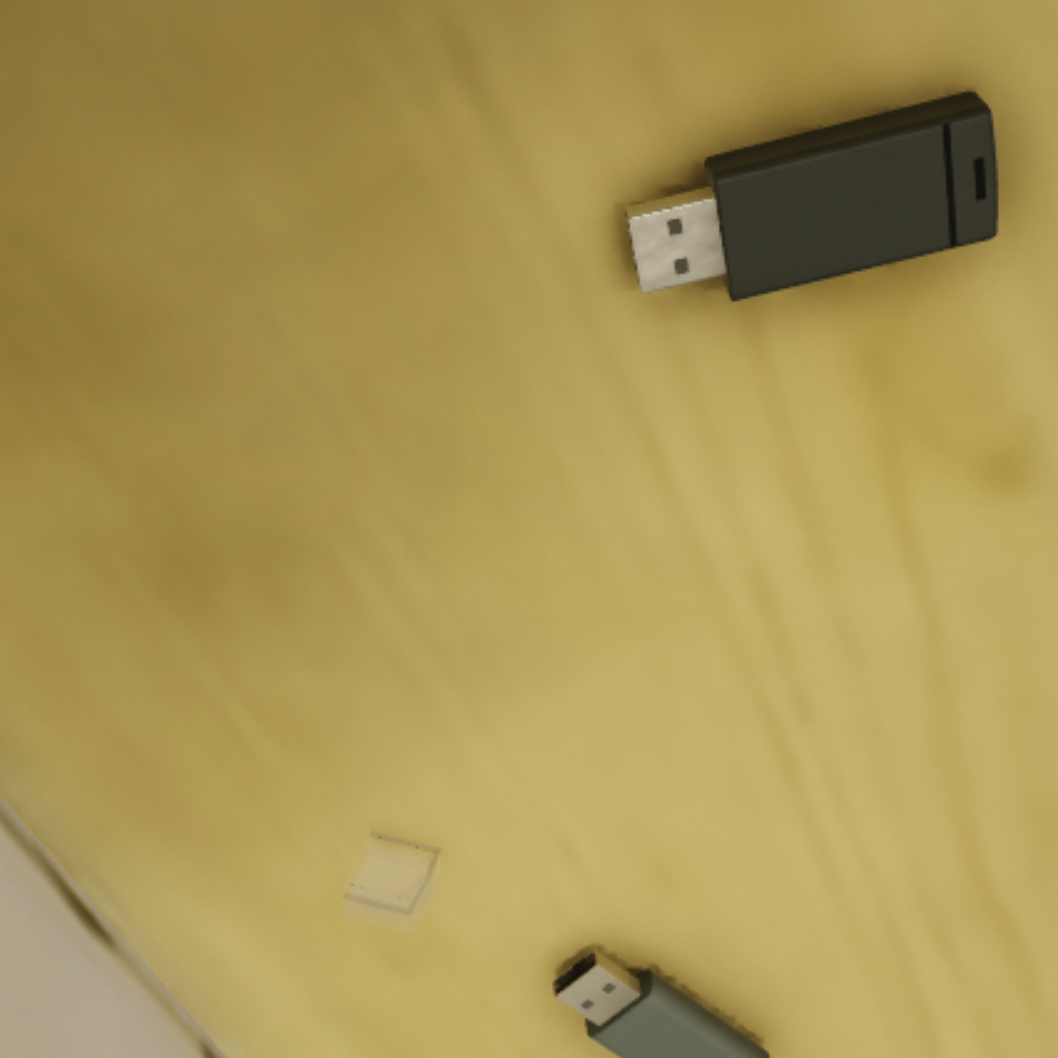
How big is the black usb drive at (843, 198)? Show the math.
True size ≈ 5.2 cm
Opposite edges: (632, 251), (995, 161)
Size in the image = sqrt((995 - 632)^2 + (251 - 161)^2) = 374 px
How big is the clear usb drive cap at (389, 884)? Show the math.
True size ≈ 1.8 cm
Opposite edges: (379, 925), (402, 839)
Size in the image = sqrt((402 - 379)^2 + (925 - 839)^2) = 89 px
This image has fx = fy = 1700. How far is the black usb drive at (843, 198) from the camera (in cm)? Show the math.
Depth = focal length * true size / size in the image = 1700 * 5.2 / 374 = 23.6 cm
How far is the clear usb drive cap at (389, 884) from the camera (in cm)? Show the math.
Depth = focal length * true size / size in the image = 1700 * 1.8 / 89 = 34.4 cm
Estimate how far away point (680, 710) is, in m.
0.31
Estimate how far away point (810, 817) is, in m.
0.32
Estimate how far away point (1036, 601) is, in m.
0.29
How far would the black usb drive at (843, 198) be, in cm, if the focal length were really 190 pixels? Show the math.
Depth = focal length * true size / size in the image = 190 * 5.2 / 374 = 2.6 cm
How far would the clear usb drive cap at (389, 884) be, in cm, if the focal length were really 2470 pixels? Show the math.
Depth = focal length * true size / size in the image = 2470 * 1.8 / 89 = 50.0 cm
